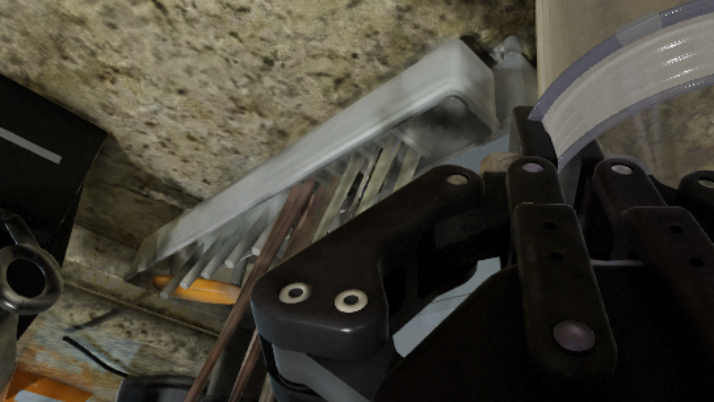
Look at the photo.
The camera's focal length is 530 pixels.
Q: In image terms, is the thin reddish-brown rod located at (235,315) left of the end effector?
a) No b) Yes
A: b
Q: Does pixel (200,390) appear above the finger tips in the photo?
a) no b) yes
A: a
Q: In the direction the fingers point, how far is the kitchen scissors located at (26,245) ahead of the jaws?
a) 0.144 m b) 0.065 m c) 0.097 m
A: a
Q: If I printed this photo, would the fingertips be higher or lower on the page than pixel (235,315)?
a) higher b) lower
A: a
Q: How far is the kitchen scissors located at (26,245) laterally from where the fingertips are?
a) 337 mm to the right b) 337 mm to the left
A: b
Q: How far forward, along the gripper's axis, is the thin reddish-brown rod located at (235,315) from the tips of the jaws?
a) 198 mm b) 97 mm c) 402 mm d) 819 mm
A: b
